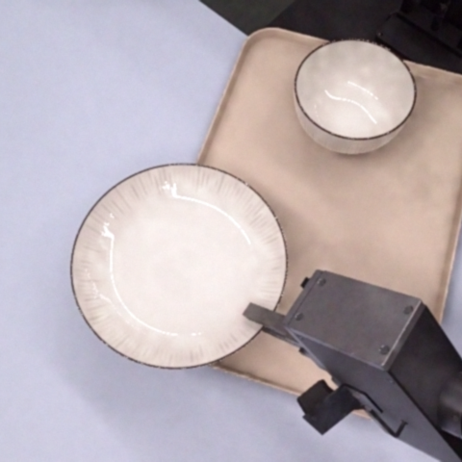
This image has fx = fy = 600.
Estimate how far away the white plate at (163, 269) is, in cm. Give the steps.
Real span ≈ 18.1 cm
Opposite edges: (70, 266), (287, 266)
Span in the image = 287 - 70 = 217 px
Depth = focal length × real span / span in the image = 600 × 18.1 / 217 = 50.0 cm
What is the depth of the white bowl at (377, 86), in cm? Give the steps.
Real span ≈ 11.7 cm
Opposite edges: (294, 96), (416, 96)
Span in the image = 416 - 294 = 122 px
Depth = focal length × real span / span in the image = 600 × 11.7 / 122 = 57.5 cm
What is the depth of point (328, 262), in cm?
57.8
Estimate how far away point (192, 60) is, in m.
0.673
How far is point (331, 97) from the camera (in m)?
0.637
